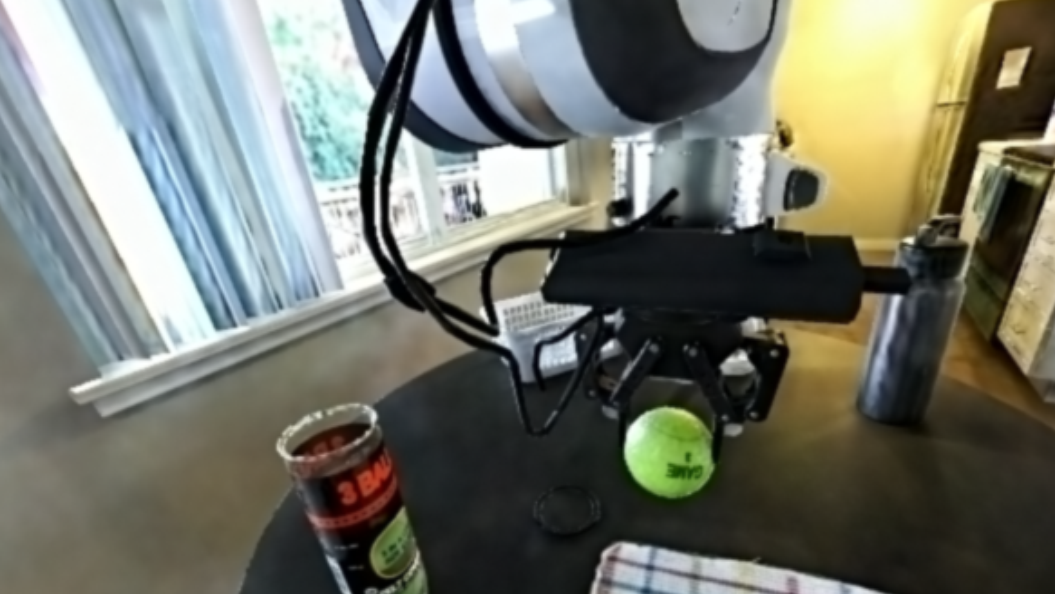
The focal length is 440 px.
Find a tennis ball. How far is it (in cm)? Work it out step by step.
Pixel: (654, 440)
Edge pixels: (662, 407), (674, 497)
Apparent size = sqrt((674 - 662)^2 + (497 - 407)^2) = 91 px
Physical size ≈ 6.7 cm
Depth = focal length * physical size / apparent size = 440 * 6.7 / 91 = 32.4 cm
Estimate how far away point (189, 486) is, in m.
0.843
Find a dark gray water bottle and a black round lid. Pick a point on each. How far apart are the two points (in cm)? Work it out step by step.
Dark gray water bottle: pixel (921, 321), depth ≈ 56.2 cm
Black round lid: pixel (563, 511), depth ≈ 54.6 cm
Difference across the image ≈ 51.3 cm
Depth difference = 56.2 - 54.6 = 1.6 cm
Straight-line distance = sqrt(difference across the image^2 + depth difference^2) = sqrt(51.3^2 + 1.6^2) = 51.3 cm
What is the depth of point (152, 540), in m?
0.805
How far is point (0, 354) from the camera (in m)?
0.623
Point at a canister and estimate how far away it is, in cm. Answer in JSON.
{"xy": [333, 469], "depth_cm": 33.5}
